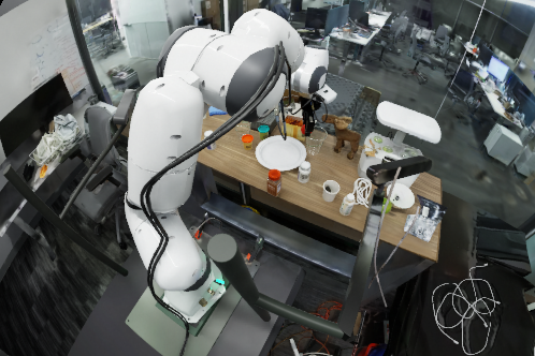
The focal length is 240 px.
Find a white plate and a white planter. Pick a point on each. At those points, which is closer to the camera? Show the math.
White plate: at (288, 159), depth: about 102.3 cm
White planter: at (381, 156), depth: about 88.3 cm
Compare the depths: 88.3 < 102.3
Closer: white planter
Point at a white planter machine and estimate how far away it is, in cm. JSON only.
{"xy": [402, 119], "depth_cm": 77.4}
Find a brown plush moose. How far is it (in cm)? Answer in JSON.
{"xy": [338, 124], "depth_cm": 97.1}
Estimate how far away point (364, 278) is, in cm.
39.4
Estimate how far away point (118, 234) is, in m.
1.654
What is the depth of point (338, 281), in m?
1.740
